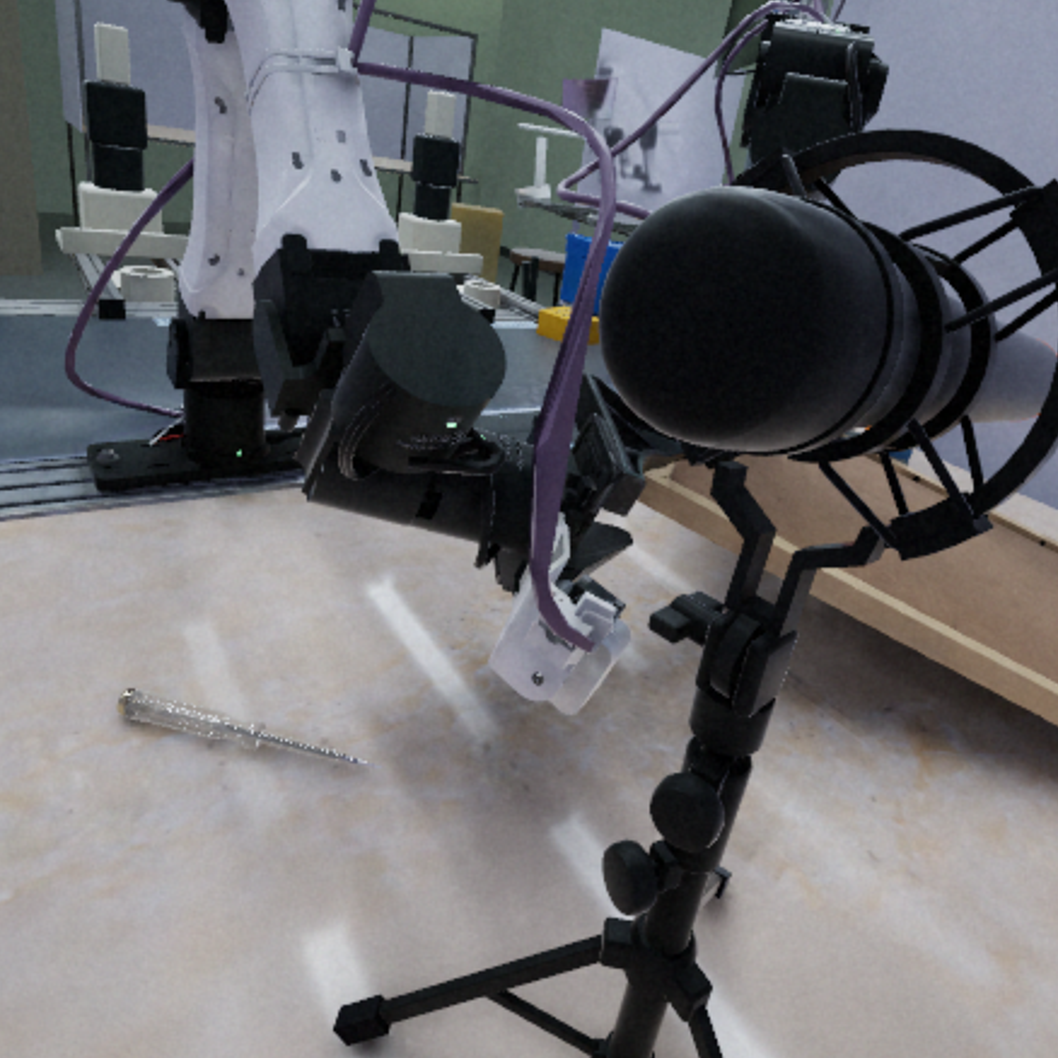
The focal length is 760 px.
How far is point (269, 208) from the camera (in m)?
0.37
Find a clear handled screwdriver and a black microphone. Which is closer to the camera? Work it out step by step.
Clear handled screwdriver: at (160, 706), depth: about 38.2 cm
Black microphone: at (747, 298), depth: about 11.4 cm
Depths: 11.4 < 38.2
Closer: black microphone
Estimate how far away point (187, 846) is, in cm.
32.8
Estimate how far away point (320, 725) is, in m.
0.40
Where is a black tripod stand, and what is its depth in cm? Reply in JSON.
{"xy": [670, 952], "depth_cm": 23.3}
